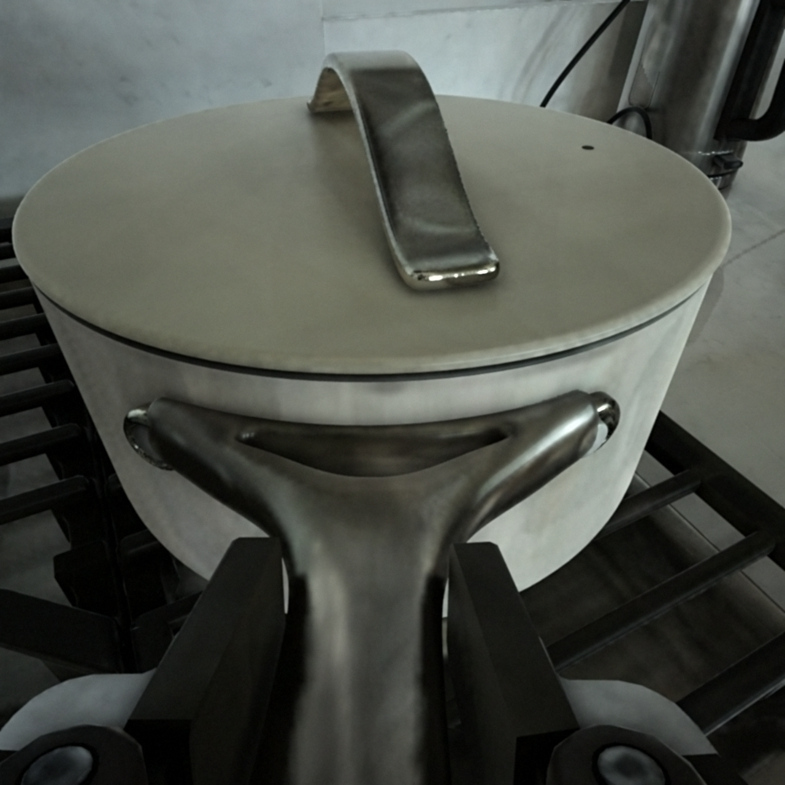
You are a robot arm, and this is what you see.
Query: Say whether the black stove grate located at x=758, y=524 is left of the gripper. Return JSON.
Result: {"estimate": false}
